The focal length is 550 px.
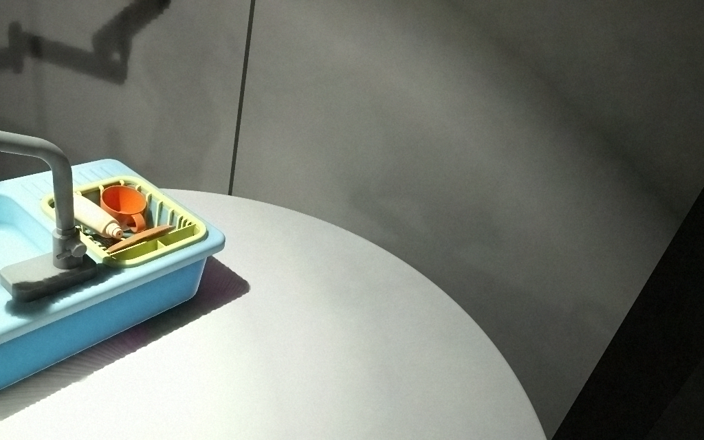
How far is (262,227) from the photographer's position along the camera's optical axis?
0.940m

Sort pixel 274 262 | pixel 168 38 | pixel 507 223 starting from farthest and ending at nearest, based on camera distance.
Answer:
pixel 168 38 > pixel 507 223 > pixel 274 262

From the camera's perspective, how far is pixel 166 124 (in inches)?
55.51

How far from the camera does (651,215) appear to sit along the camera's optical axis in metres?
1.094

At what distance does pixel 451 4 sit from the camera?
1.061 metres

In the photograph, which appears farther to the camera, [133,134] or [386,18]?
[133,134]

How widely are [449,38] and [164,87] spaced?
71.9 centimetres

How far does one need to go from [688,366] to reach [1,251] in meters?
1.340

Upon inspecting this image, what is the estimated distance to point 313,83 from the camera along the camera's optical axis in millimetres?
1226

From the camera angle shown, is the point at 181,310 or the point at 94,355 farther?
the point at 181,310

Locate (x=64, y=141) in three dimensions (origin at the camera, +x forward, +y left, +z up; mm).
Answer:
(1556, 819, 224)

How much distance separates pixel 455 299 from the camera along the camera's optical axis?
1329mm

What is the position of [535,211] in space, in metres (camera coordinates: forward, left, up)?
(1.172, -0.394, 0.018)

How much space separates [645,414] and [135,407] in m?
1.209

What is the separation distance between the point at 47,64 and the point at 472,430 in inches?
56.01

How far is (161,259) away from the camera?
649mm

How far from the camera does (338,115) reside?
1237 mm
